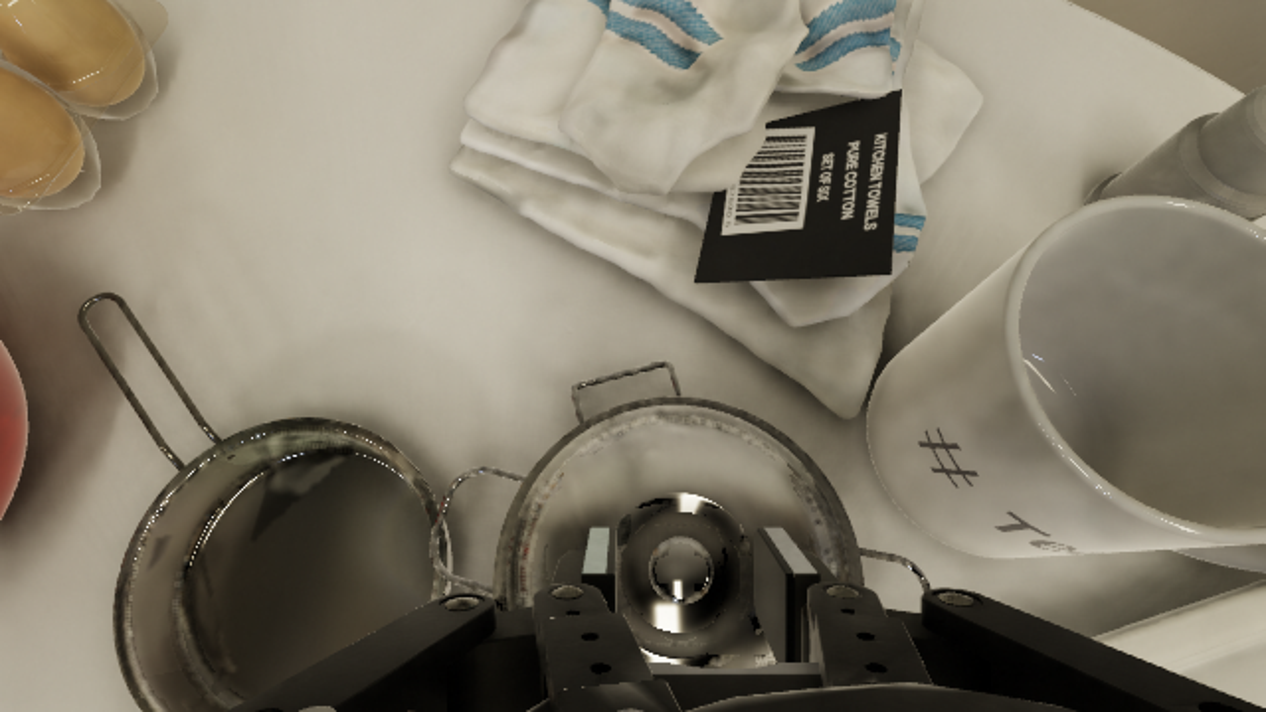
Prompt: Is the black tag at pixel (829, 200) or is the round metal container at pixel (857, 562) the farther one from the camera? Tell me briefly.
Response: The black tag is deeper.

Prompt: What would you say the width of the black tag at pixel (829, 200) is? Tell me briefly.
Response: 5.6 centimetres

